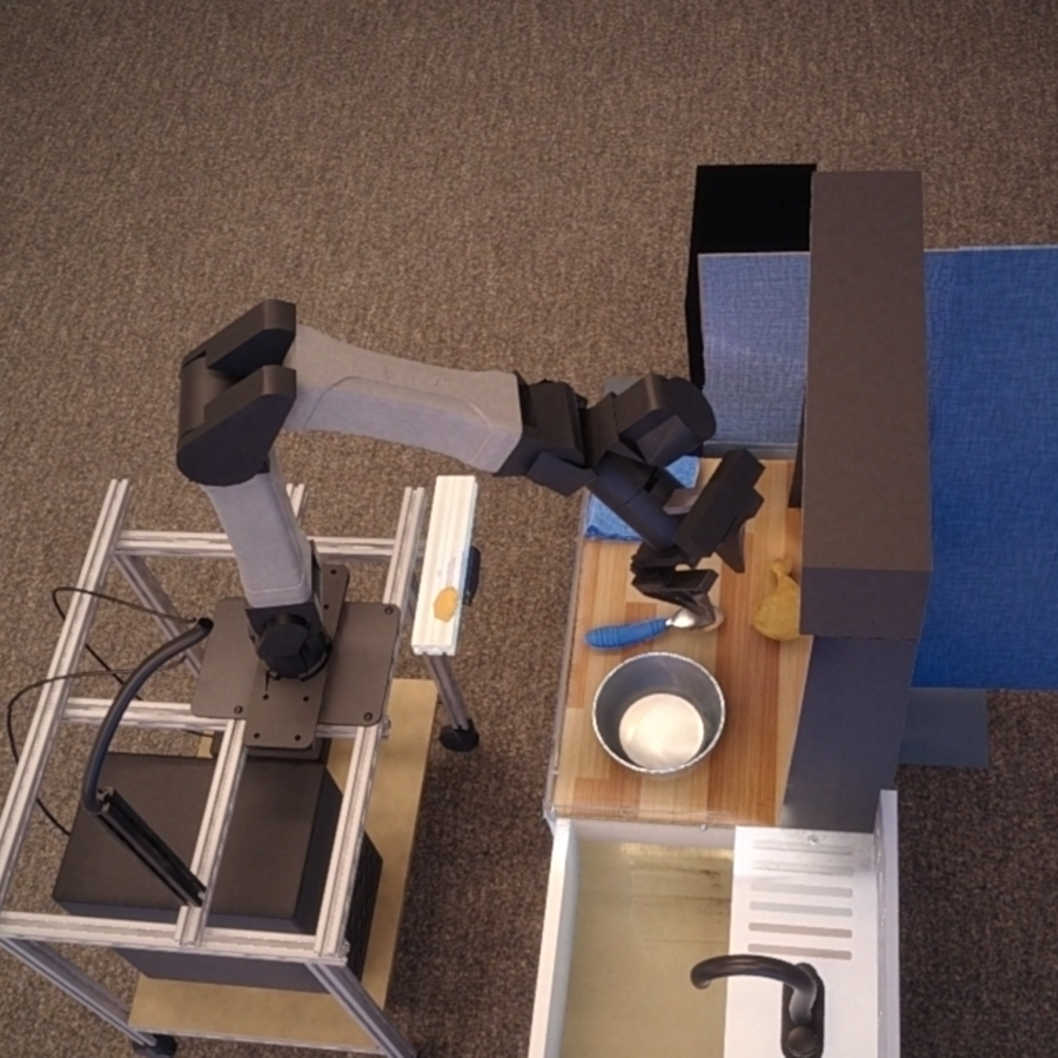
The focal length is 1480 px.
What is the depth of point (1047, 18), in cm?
253.6
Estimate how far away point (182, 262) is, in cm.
249.0
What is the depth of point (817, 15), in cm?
261.6
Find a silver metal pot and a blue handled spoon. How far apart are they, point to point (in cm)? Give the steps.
Silver metal pot: at (642, 704), depth ≈ 135.7 cm
Blue handled spoon: at (655, 628), depth ≈ 138.5 cm
Offset in the image plane ≈ 6.9 cm
Depth offset = 138.5 - 135.7 = 2.8 cm
Straight-line distance = √(offset in the image plane² + depth offset²) = √(6.9² + 2.8²) = 7.4 cm
